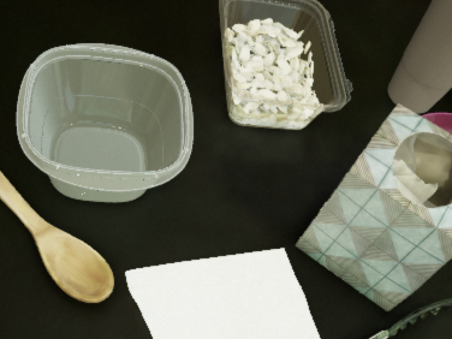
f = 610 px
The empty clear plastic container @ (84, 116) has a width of 16.0 centimeters.
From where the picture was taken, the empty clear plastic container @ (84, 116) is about 65.2 centimeters away.
